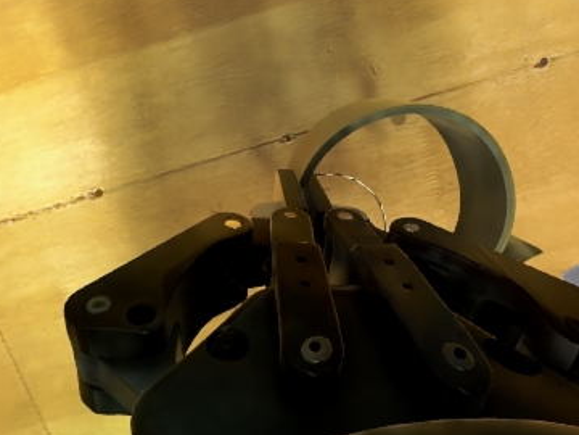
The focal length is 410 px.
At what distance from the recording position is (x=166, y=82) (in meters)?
0.24

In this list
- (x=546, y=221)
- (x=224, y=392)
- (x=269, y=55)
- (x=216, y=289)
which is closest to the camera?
(x=224, y=392)

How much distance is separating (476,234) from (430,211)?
0.10m

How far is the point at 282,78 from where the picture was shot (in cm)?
24.8

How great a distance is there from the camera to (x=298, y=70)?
24.8 centimetres

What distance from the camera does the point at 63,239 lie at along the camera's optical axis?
0.25 metres

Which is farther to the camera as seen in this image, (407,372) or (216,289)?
(216,289)

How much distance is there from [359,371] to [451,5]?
244 mm

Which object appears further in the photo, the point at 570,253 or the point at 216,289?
the point at 570,253

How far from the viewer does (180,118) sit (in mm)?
244

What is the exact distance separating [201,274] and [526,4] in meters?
0.26

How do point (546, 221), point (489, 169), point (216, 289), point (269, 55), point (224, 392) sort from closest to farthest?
point (224, 392) → point (216, 289) → point (489, 169) → point (269, 55) → point (546, 221)

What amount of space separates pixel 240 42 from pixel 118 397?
0.694 feet

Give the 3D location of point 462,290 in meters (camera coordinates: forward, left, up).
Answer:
(0.119, -0.044, -0.019)

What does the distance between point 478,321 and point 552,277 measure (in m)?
0.02

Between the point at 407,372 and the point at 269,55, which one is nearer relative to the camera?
the point at 407,372

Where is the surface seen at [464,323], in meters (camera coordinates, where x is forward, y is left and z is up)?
(0.099, -0.037, -0.023)

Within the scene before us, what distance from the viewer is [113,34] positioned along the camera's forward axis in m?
0.22

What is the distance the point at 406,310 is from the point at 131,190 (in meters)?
0.21

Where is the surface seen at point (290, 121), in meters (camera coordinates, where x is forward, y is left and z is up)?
(0.255, 0.002, 0.061)

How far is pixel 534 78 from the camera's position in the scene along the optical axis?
0.27 meters

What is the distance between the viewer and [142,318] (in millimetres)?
80

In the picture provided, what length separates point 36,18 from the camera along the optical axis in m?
0.21
